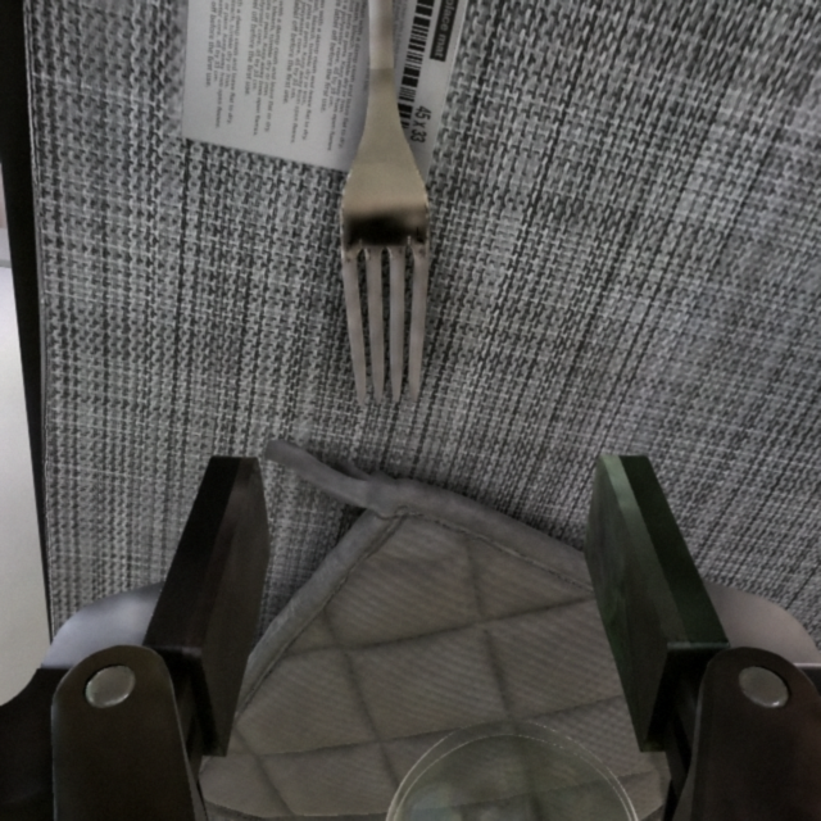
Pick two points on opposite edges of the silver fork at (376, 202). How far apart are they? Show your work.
Real span ≈ 2.2 cm
Endpoints: (341, 202), (428, 202)
Apparent span = 428 - 341 = 87 px
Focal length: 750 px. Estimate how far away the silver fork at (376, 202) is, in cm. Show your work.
Distance = focal length * real span / apparent span = 750 * 2.2 / 87 = 19.0 cm
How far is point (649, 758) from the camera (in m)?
0.307
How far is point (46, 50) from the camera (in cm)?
17.1
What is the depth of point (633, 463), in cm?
11.4
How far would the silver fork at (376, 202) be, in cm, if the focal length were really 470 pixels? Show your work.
Distance = focal length * real span / apparent span = 470 * 2.2 / 87 = 11.9 cm
